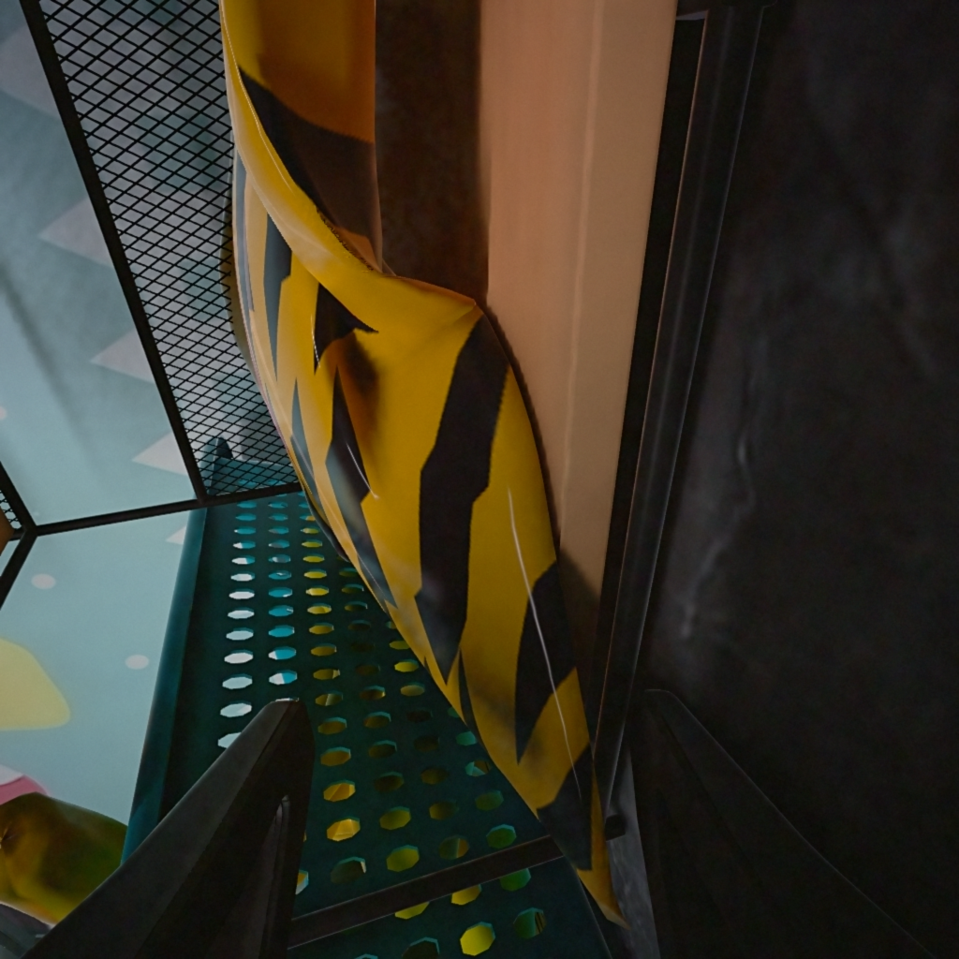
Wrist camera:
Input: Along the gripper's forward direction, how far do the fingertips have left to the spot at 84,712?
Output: About 22.2 centimetres along the axis.
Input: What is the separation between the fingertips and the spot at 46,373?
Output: 30.7 centimetres away.
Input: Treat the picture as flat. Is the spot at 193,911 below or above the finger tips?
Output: In the picture, the spot at 193,911 is below the finger tips.
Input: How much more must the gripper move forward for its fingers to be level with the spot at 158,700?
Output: About 4.7 centimetres along the axis.
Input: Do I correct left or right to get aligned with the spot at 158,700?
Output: I'm going with left.
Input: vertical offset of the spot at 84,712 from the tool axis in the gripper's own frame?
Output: The gripper's vertical error to the spot at 84,712, expressed in its own frame, is 27.3 centimetres down.
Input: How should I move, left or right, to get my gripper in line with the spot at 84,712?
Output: That's left.
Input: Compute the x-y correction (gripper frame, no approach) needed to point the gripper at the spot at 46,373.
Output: The alignment correction needed for the spot at 46,373 in gripper coordinates is 21.1 centimetres to the left and 1.7 centimetres down.
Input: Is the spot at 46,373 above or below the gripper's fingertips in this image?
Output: In the image, the spot at 46,373 is above the gripper's fingertips.
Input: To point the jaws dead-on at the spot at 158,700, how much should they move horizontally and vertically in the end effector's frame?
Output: Go 8.6 centimetres to the left and 4.9 centimetres down.
